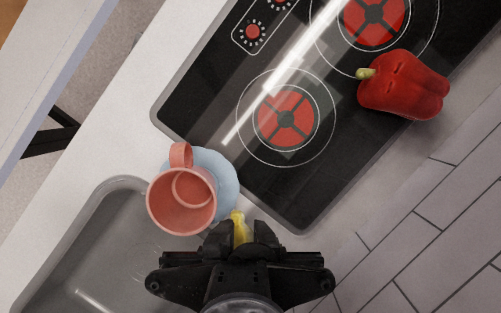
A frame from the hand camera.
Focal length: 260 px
Operator: What's the left/right, up/down, in/out move that gets the jaws onto the red cup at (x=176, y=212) (inches)?
Robot: Left 2.4 inches, up 0.2 inches, forward 1.4 inches
